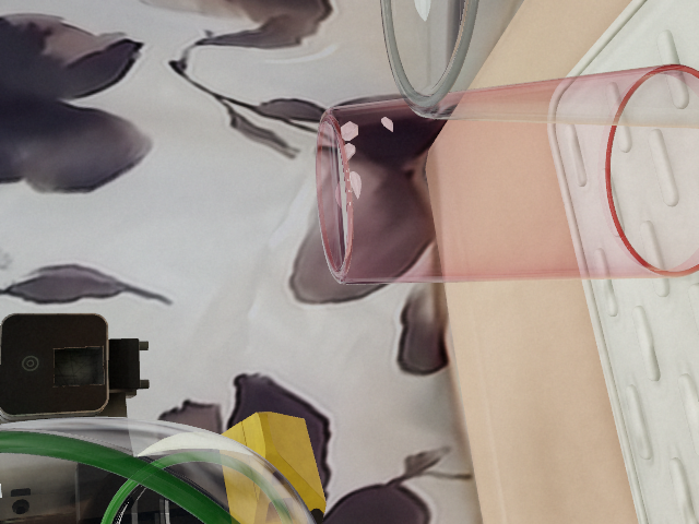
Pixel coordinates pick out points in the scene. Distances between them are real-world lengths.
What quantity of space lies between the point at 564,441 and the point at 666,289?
0.142 meters

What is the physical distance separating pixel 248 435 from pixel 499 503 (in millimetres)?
329

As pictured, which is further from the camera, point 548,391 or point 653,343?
point 548,391

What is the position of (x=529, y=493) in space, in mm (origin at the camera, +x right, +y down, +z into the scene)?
(116, 150, 464)

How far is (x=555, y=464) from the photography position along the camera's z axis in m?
0.424

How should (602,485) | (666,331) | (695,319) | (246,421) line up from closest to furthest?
(246,421) < (695,319) < (666,331) < (602,485)

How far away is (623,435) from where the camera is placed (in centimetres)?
34.2

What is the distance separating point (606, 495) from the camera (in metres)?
0.370

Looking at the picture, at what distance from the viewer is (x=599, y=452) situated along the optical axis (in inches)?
14.72

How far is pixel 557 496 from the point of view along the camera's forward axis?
42.5 centimetres

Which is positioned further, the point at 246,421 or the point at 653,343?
the point at 653,343

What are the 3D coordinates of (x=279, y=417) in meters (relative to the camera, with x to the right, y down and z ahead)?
(-0.024, 0.052, 0.240)

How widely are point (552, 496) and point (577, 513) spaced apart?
2.9 cm

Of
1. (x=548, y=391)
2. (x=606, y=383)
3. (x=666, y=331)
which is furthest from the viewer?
(x=548, y=391)

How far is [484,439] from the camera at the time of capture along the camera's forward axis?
533 millimetres

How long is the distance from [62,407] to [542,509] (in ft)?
0.988

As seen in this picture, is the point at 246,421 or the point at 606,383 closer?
the point at 246,421

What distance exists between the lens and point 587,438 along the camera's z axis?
1.263 ft

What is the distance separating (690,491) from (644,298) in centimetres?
8.3

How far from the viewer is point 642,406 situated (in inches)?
12.93

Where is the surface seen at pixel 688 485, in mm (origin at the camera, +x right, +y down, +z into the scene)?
(142, 94, 301)

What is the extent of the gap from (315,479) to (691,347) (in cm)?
16.3

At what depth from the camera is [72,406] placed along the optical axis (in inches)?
11.19
